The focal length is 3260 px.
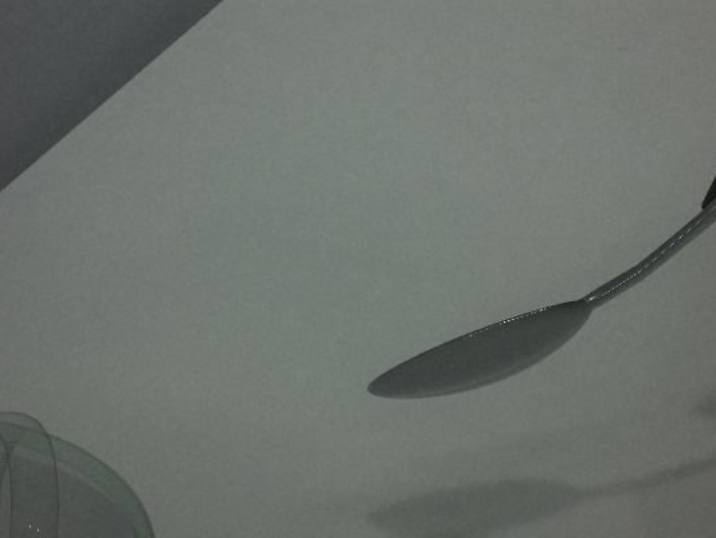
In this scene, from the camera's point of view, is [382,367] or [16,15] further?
[16,15]

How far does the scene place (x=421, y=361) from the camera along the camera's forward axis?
1.853 ft

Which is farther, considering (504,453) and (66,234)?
(66,234)

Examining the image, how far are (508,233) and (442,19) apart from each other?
0.364ft

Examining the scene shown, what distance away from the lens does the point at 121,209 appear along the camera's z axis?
711mm

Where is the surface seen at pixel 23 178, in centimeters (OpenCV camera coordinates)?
(-7.5, -2.0, 72.8)

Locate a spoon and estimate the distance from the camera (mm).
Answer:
(427, 379), 568 mm

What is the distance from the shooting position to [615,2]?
0.787m

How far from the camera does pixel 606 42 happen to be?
76.8 centimetres

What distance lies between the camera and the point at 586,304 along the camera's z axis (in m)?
0.568

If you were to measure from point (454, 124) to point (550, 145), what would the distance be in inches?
0.98

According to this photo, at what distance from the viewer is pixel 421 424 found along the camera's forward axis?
0.624 metres

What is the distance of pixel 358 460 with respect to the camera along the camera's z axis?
2.016 feet

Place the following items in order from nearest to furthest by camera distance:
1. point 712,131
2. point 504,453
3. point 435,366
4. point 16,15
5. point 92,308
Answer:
point 435,366 → point 504,453 → point 92,308 → point 712,131 → point 16,15

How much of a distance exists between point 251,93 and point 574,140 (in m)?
0.081

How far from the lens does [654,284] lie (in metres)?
0.665

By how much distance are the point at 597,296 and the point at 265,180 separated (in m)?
0.164

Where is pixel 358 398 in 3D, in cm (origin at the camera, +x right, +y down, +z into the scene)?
(0.0, 2.5, 63.4)
